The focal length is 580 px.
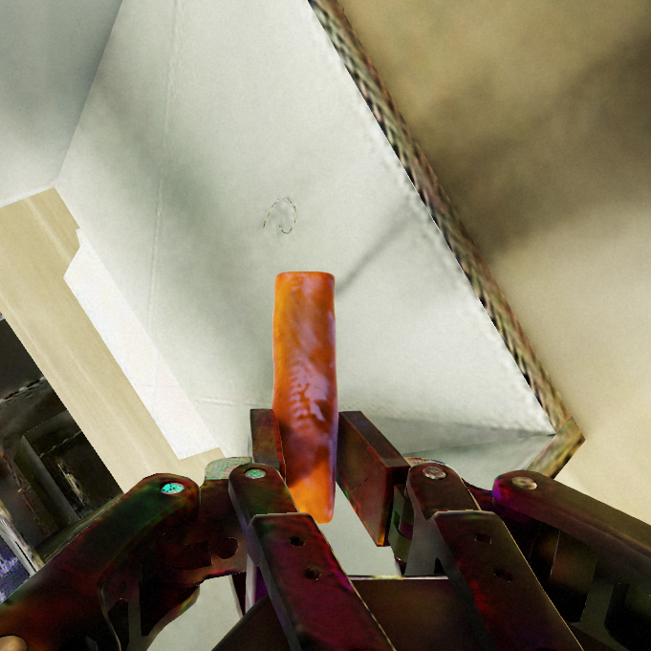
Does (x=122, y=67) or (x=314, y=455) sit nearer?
(x=314, y=455)

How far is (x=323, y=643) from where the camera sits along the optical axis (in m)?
0.07

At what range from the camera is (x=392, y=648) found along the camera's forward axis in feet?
0.24

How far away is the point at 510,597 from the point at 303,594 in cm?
3.0

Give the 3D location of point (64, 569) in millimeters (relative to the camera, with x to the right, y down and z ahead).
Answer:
(-43, 40, 86)

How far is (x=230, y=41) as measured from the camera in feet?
0.91

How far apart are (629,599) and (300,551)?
6.9cm

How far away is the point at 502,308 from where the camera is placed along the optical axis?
26.4cm

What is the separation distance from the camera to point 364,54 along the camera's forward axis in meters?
0.26

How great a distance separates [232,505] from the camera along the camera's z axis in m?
0.12

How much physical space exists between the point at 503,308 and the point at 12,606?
22.7 cm

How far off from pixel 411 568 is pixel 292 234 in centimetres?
21.4

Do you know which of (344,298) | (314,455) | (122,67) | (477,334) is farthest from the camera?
(122,67)

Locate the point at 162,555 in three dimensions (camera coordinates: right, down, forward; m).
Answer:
(-0.034, 0.048, 0.114)

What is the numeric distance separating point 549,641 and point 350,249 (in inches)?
8.81

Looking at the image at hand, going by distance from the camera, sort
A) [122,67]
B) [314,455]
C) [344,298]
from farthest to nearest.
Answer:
1. [122,67]
2. [344,298]
3. [314,455]

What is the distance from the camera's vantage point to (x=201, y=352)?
0.43 m

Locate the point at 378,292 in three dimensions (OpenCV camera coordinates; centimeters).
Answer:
(2.2, -1.4, 29.0)

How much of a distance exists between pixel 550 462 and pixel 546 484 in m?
0.13

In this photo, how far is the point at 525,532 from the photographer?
126 mm

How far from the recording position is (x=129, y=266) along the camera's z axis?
0.44m

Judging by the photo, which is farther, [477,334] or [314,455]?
[477,334]
